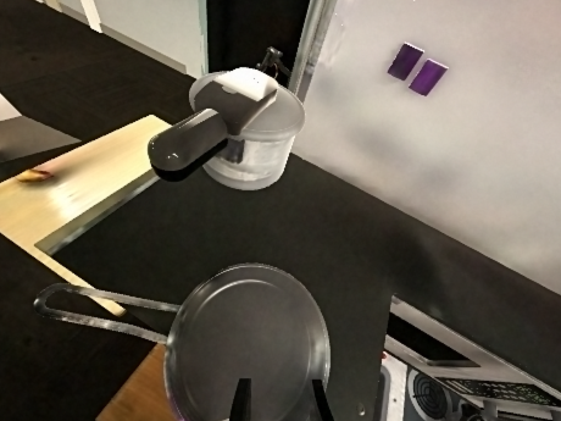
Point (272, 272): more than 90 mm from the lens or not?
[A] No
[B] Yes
B
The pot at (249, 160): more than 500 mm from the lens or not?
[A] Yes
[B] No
B
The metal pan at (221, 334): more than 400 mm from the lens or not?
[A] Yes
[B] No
B
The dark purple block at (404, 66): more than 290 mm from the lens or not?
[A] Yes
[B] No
A
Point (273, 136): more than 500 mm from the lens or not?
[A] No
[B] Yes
A
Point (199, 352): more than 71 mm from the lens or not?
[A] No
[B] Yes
B
